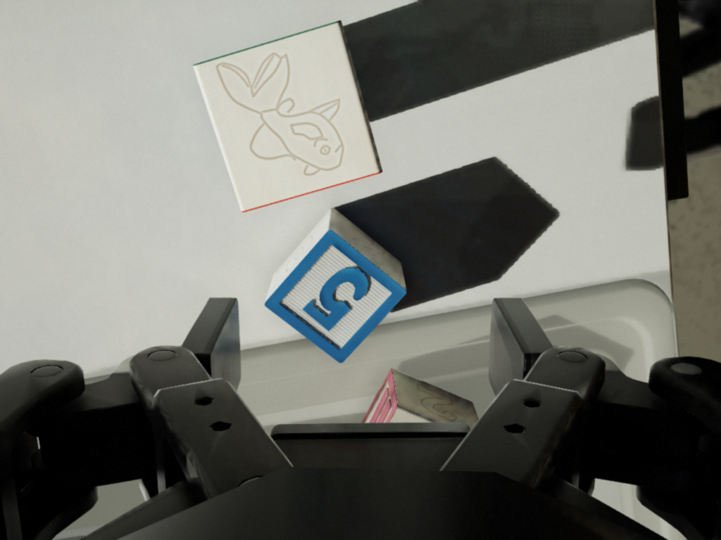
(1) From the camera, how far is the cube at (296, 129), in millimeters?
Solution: 159
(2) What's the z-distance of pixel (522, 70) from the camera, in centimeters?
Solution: 24.5
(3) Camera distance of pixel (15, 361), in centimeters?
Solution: 26.9
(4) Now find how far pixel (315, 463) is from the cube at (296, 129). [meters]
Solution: 0.071
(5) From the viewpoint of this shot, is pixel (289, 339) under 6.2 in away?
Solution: no
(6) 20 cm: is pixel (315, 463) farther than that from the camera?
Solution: no
